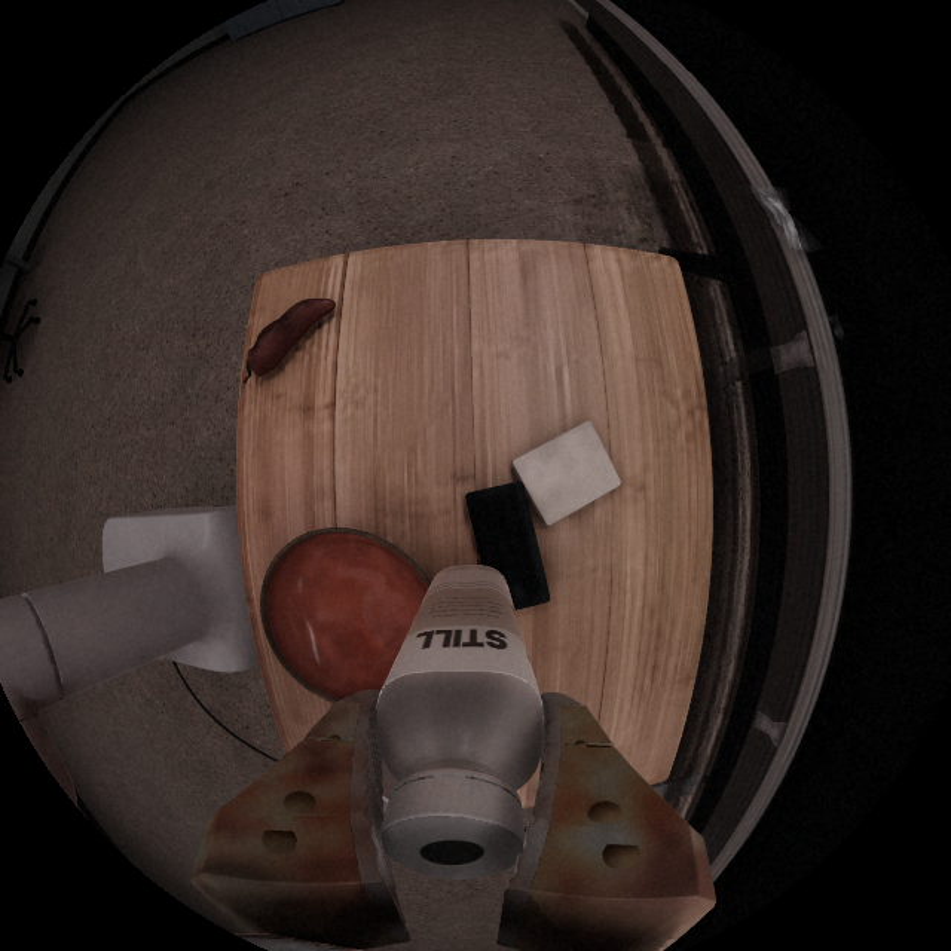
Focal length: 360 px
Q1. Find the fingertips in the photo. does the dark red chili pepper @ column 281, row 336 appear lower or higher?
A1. higher

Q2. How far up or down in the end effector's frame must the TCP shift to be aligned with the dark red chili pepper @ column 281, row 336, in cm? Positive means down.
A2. -25.1

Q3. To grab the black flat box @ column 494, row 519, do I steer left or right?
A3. right

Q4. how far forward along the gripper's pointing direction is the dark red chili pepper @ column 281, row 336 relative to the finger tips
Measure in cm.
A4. 22.5

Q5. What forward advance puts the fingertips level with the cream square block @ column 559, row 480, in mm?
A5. 243

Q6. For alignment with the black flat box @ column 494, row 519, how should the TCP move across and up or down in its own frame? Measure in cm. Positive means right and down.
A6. 2.3, -5.0

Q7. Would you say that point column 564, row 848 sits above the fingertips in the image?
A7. no

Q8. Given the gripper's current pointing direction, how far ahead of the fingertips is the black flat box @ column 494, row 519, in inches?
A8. 9.3

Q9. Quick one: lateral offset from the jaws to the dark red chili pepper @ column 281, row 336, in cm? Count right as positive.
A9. -21.5

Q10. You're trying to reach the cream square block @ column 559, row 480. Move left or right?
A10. right

